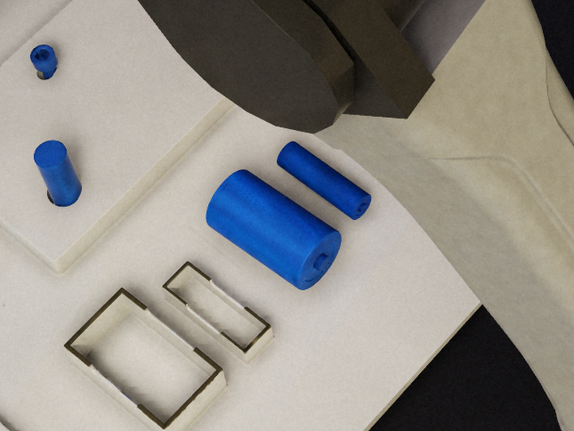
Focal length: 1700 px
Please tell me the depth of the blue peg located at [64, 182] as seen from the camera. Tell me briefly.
Around 32.1in.
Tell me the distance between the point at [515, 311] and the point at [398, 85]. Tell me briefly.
roughly 4.7in
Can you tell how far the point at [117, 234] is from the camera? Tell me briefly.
That's 32.9in.
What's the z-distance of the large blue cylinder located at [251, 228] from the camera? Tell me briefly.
I'd estimate 31.3in.
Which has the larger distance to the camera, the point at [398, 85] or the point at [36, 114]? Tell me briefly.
The point at [36, 114], it's more distant.
